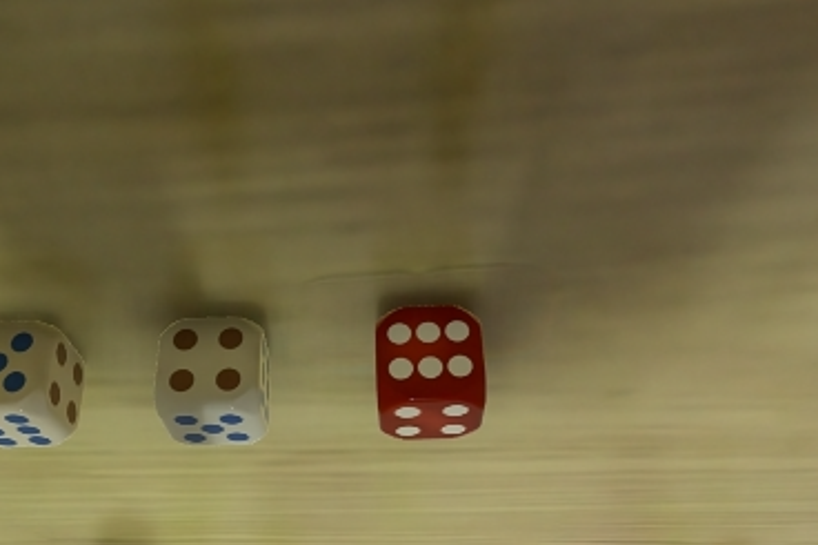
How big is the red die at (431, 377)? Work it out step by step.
True size ~ 1.8 cm
Endpoints: (431, 304), (431, 437)
Size in pixels = 437 - 304 = 133 px
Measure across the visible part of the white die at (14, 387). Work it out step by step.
True size ~ 1.8 cm
Endpoints: (14, 322), (14, 446)
Size in pixels = 446 - 322 = 124 px
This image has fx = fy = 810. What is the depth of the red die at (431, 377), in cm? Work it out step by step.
Depth = focal length * true size / size in pixels = 810 * 1.8 / 133 = 11.0 cm
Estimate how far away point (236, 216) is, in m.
0.09
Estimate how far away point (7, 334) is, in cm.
10.9
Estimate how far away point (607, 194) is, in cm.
8.7
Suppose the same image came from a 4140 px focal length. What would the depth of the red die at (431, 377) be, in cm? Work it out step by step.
Depth = focal length * true size / size in pixels = 4140 * 1.8 / 133 = 56.0 cm
